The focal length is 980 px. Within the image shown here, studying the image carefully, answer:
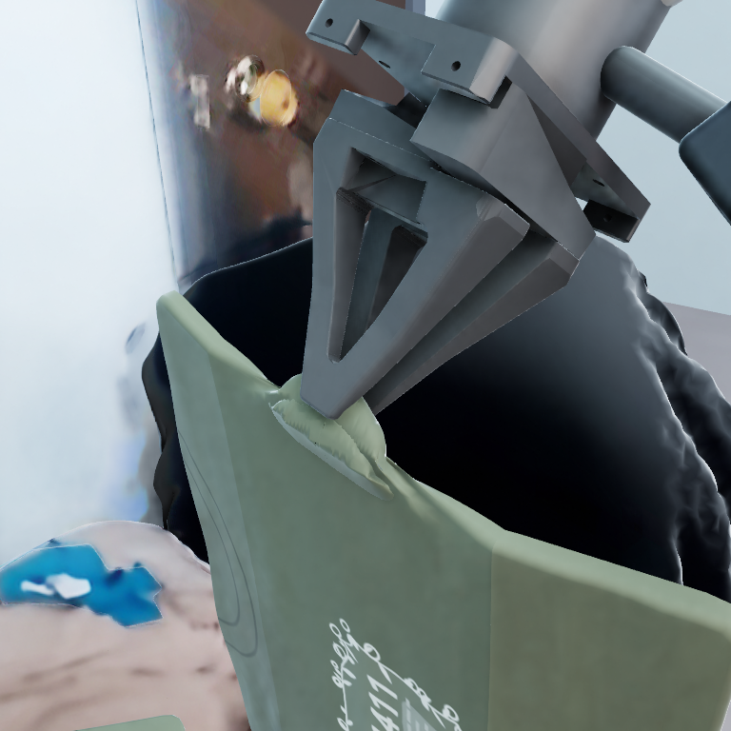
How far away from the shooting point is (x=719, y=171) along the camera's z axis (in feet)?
0.70

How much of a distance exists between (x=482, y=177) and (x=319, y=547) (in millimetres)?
150

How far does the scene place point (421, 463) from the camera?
1045 millimetres

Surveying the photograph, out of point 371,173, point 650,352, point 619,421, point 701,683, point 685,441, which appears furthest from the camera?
point 650,352

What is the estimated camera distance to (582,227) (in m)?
0.28

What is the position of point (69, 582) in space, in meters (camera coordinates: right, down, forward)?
(-0.313, 0.228, 1.032)

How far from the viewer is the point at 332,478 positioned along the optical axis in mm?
296

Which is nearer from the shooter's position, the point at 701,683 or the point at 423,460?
the point at 701,683

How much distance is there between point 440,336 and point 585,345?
1018 mm

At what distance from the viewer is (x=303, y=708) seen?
1.383ft

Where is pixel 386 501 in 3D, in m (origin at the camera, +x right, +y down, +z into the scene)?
(0.006, 0.038, 0.278)

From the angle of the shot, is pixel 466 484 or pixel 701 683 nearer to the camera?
pixel 701 683

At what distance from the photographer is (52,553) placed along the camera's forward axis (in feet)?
3.56

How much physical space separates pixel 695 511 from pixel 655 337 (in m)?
0.37

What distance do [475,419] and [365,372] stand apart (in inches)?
31.16

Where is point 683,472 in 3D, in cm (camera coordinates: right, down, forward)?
(38.5, 12.9, 118.3)

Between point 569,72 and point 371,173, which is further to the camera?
point 371,173

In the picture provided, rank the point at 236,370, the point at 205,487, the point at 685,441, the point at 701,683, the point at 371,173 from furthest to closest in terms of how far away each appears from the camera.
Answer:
the point at 685,441
the point at 205,487
the point at 236,370
the point at 371,173
the point at 701,683

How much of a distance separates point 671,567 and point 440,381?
0.33m

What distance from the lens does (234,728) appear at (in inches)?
36.53

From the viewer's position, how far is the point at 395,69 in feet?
0.92

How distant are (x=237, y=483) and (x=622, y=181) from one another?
0.17 m

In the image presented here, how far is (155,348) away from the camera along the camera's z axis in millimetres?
1173
